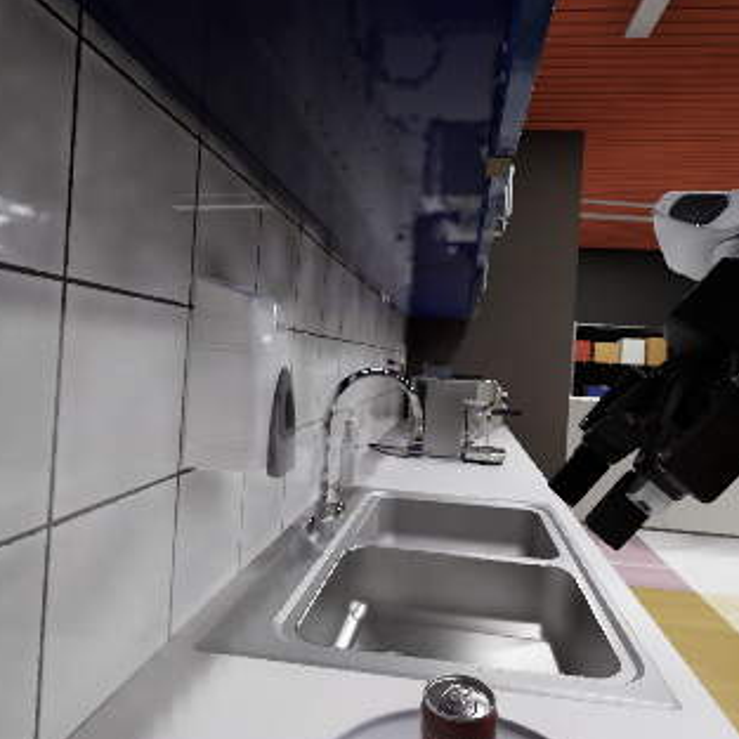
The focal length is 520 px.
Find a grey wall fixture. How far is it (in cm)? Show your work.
Position in the image: (284, 395)
Edges: (280, 368), (280, 476)
Apparent size = 476 - 368 = 108 px
Real size: about 13.7 cm
Distance from the camera = focal length * real size / apparent size = 520 * 13.7 / 108 = 66.0 cm
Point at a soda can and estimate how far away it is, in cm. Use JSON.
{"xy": [449, 700], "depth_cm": 38.7}
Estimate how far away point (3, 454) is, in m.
0.379
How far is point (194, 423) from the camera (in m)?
0.636
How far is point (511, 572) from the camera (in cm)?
97.0
